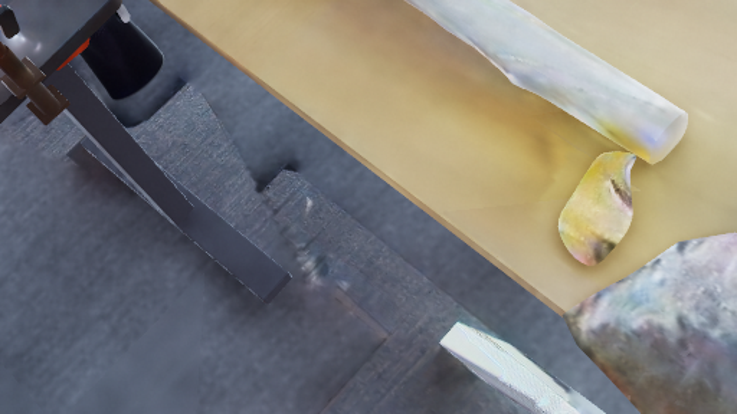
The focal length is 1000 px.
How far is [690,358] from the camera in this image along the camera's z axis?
93.5 centimetres

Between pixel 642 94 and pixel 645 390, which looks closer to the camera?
pixel 645 390

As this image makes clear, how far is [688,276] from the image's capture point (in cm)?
97.1

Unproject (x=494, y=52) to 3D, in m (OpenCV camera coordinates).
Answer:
(0.137, -0.168, 1.089)

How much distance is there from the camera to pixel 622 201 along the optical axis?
101.0 cm

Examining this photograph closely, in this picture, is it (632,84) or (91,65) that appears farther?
(91,65)

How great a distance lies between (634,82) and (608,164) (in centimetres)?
9.0

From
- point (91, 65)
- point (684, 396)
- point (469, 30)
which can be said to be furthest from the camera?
point (91, 65)

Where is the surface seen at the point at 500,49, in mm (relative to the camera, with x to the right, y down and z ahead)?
(142, -170, 1082)

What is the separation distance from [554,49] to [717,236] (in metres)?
0.255

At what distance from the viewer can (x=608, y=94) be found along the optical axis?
1.029 meters

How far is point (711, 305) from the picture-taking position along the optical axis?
950 mm

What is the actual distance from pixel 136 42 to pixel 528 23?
105.5 centimetres

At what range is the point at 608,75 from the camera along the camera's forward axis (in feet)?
3.406

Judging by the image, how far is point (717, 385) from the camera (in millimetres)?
919

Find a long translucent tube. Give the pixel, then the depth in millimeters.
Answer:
(649, 112), 1013 millimeters

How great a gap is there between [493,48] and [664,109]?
0.639 ft

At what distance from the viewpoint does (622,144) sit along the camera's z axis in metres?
1.039
